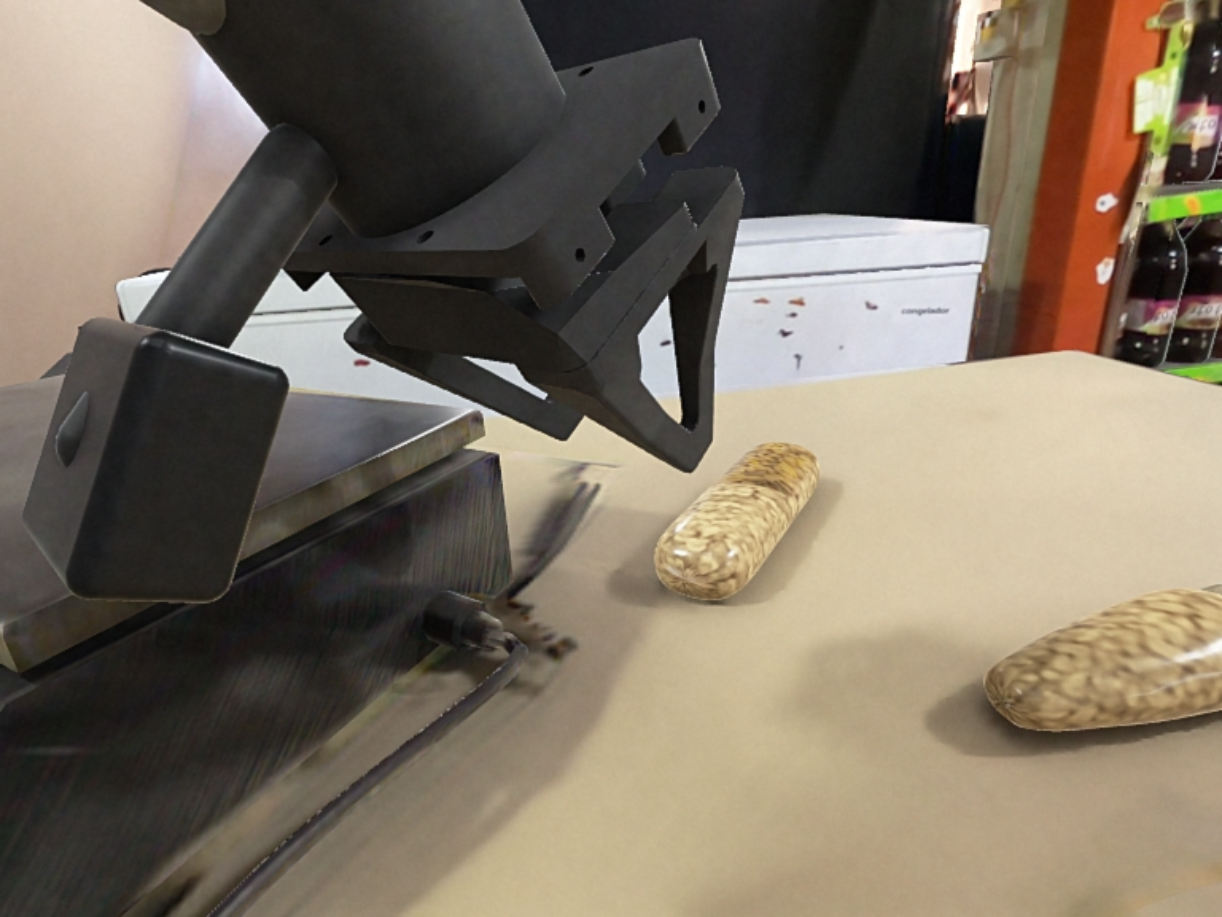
Query: Would the filled nut bag at x=756, y=502 go between two walls 0.1 m apart? Answer yes or no.
Result: Yes
Query: Distance of the dark power cord at x=374, y=779 from the lens? In m, please. Number only.
Result: 0.194
Query: what is distance of the filled nut bag at x=756, y=502 to the camera
In m, please. Number only.
Result: 0.348
Query: Measure the straight-line distance from the dark power cord at x=374, y=779 to the filled nut bag at x=756, y=502. In m, please. Number only.
Result: 0.224
